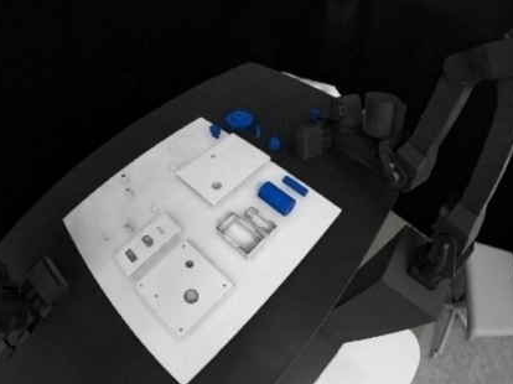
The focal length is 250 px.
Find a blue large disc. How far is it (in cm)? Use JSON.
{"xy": [236, 118], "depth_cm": 53.0}
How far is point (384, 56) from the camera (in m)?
0.917
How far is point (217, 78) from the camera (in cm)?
66.2
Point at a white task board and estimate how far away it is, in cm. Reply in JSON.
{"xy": [216, 237], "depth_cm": 39.3}
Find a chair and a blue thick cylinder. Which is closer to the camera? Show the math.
Chair: pixel (487, 264), depth ≈ 85.6 cm
Blue thick cylinder: pixel (275, 197), depth ≈ 40.4 cm
Compare the depths: 40.4 < 85.6
Answer: blue thick cylinder
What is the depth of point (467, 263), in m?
0.876
